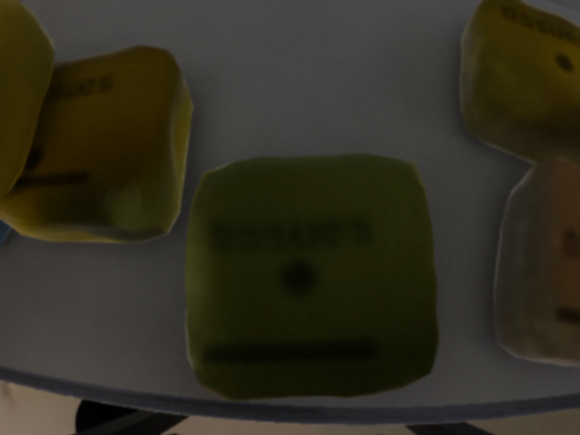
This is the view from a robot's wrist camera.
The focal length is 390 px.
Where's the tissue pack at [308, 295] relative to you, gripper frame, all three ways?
right: 11 mm, up: 10 mm and forward: 59 mm
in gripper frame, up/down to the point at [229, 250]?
up: 23 mm
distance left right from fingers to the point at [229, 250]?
left: 20 mm
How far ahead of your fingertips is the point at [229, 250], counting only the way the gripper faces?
70 mm
